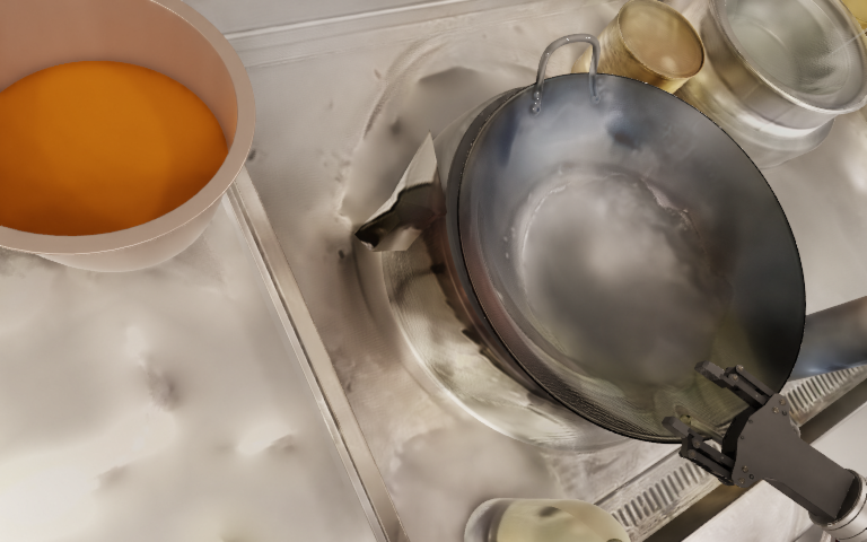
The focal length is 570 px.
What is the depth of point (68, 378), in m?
0.610
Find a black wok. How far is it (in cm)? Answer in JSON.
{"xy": [607, 178], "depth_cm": 78.1}
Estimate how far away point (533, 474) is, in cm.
72.5
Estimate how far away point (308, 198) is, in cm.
77.4
